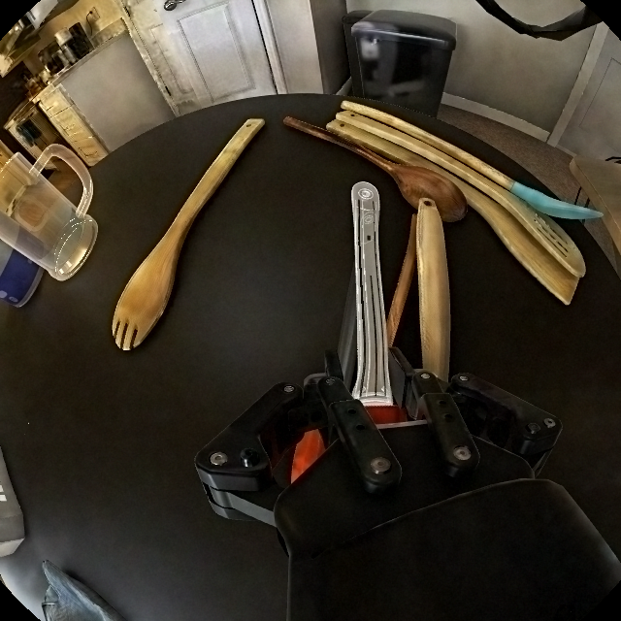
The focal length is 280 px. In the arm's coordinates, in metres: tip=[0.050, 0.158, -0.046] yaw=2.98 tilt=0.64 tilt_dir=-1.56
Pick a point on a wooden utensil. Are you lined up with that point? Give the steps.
Wooden utensil: pixel (431, 280)
Going straight down, the gripper lands at: (360, 366)
Error right in the image ~ 0.051 m
Error up in the image ~ 0.051 m
Image right, in the arm's axes = (cos(yaw), sin(yaw)) = (cos(2.98), sin(2.98)) = (-0.987, 0.161)
Image up, in the arm's axes = (-sin(yaw), cos(yaw)) = (-0.161, -0.987)
Move = error right * image right + error up * image up = 0.051 * (-0.987, 0.161) + 0.051 * (-0.161, -0.987) = (-0.059, -0.042) m
Target = tip + move = (0.050, 0.158) + (-0.059, -0.042) = (-0.009, 0.116) m
Length of the move = sqrt((-0.059)**2 + (-0.042)**2) = 0.072 m
Lined up (within 0.02 m)? 0.072 >= 0.02, so no
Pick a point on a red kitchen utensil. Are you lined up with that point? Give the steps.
Red kitchen utensil: pixel (365, 239)
Going straight down, the gripper lands at: (360, 366)
Error right in the image ~ 0.009 m
Error up in the image ~ 0.083 m
Image right, in the arm's axes = (cos(yaw), sin(yaw)) = (cos(2.98), sin(2.98)) = (-0.987, 0.161)
Image up, in the arm's axes = (-sin(yaw), cos(yaw)) = (-0.161, -0.987)
Move = error right * image right + error up * image up = 0.009 * (-0.987, 0.161) + 0.083 * (-0.161, -0.987) = (-0.022, -0.080) m
Target = tip + move = (0.050, 0.158) + (-0.022, -0.080) = (0.028, 0.078) m
Length of the move = sqrt((-0.022)**2 + (-0.080)**2) = 0.083 m
Lined up (within 0.02 m)? 0.083 >= 0.02, so no
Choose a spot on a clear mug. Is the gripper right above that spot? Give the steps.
Clear mug: pixel (28, 212)
Going straight down, the gripper lands at: (360, 366)
Error right in the image ~ -0.304 m
Error up in the image ~ 0.128 m
Image right, in the arm's axes = (cos(yaw), sin(yaw)) = (cos(2.98), sin(2.98)) = (-0.987, 0.161)
Image up, in the arm's axes = (-sin(yaw), cos(yaw)) = (-0.161, -0.987)
Move = error right * image right + error up * image up = -0.304 * (-0.987, 0.161) + 0.128 * (-0.161, -0.987) = (0.279, -0.175) m
Target = tip + move = (0.050, 0.158) + (0.279, -0.175) = (0.329, -0.017) m
Length of the move = sqrt(0.279**2 + (-0.175)**2) = 0.329 m
Lined up (within 0.02 m)? 0.329 >= 0.02, so no
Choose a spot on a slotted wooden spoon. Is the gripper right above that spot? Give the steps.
Slotted wooden spoon: pixel (542, 221)
Going straight down, the gripper lands at: (360, 366)
Error right in the image ~ 0.187 m
Error up in the image ~ 0.113 m
Image right, in the arm's axes = (cos(yaw), sin(yaw)) = (cos(2.98), sin(2.98)) = (-0.987, 0.161)
Image up, in the arm's axes = (-sin(yaw), cos(yaw)) = (-0.161, -0.987)
Move = error right * image right + error up * image up = 0.187 * (-0.987, 0.161) + 0.113 * (-0.161, -0.987) = (-0.203, -0.081) m
Target = tip + move = (0.050, 0.158) + (-0.203, -0.081) = (-0.153, 0.077) m
Length of the move = sqrt((-0.203)**2 + (-0.081)**2) = 0.219 m
Lined up (within 0.02 m)? 0.219 >= 0.02, so no
